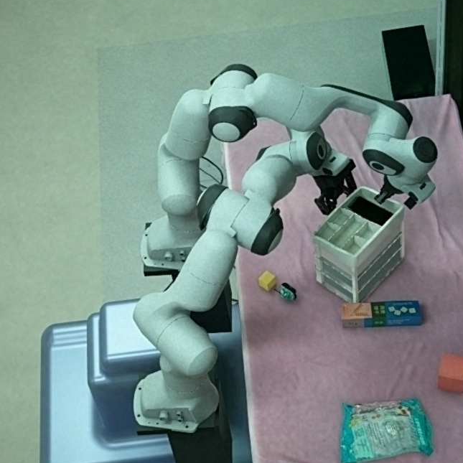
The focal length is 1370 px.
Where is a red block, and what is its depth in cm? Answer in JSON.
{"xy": [448, 377], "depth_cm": 352.3}
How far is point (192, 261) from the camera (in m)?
3.208
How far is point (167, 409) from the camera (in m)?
3.513
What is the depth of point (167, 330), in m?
3.280
